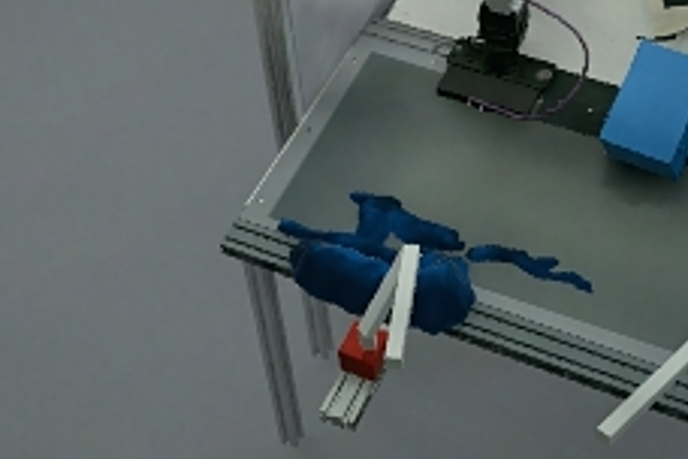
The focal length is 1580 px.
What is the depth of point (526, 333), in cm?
261.6
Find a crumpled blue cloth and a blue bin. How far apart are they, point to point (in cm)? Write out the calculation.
Crumpled blue cloth: at (442, 282), depth ~ 258.6 cm
Blue bin: at (659, 104), depth ~ 272.2 cm
Offset across the image ~ 48.4 cm
Depth offset = 272.2 - 258.6 = 13.6 cm
Straight-line distance = sqrt(offset across the image**2 + depth offset**2) = sqrt(48.4**2 + 13.6**2) = 50.3 cm
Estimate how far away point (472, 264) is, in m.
2.710
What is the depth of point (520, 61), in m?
2.967
